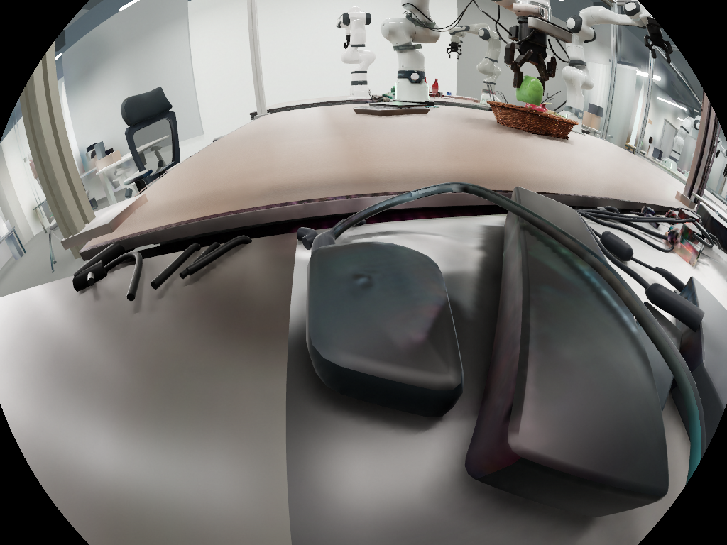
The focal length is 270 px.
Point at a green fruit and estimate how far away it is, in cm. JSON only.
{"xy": [530, 93], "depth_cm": 43.8}
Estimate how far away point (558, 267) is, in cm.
9.6
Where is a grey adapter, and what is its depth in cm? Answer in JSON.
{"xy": [416, 365], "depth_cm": 7.9}
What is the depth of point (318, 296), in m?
0.10
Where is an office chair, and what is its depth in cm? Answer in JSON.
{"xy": [139, 110], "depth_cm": 103.1}
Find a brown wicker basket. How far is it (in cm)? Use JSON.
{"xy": [521, 118], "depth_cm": 54.9}
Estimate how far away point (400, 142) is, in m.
0.35
